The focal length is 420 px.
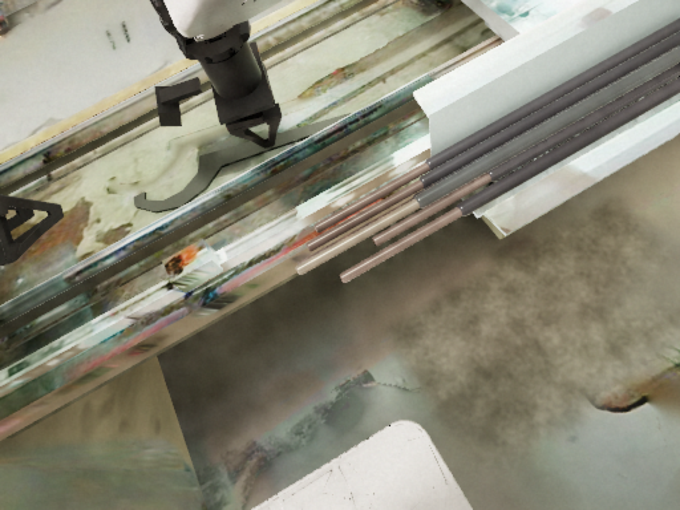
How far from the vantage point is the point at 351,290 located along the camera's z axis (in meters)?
1.229

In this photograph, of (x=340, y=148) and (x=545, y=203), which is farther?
(x=340, y=148)

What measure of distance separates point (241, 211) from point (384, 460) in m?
0.559

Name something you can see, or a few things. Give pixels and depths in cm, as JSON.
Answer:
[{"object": "dark rod", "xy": [615, 92], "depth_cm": 42.8}, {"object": "long tray", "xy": [582, 25], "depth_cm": 42.2}, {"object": "dark rods", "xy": [583, 77], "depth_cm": 45.5}, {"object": "metal guide rail", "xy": [201, 215], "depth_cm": 53.9}]

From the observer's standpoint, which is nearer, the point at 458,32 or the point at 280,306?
the point at 458,32

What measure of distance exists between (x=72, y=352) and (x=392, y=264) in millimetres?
868

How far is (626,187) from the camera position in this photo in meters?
1.227

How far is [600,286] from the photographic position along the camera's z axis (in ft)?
3.688

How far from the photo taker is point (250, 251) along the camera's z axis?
544 mm

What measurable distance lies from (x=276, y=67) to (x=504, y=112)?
1.267 ft

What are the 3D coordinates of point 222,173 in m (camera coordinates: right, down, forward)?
(-0.168, -0.117, 0.607)

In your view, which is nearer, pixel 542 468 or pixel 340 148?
pixel 340 148

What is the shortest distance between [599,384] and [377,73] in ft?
2.984

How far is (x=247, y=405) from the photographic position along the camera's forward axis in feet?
3.735

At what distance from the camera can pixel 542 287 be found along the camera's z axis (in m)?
1.146

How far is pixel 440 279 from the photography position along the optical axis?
1200 millimetres

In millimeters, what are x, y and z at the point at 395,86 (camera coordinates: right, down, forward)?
(81, -247, 623)

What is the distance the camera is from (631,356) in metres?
1.043
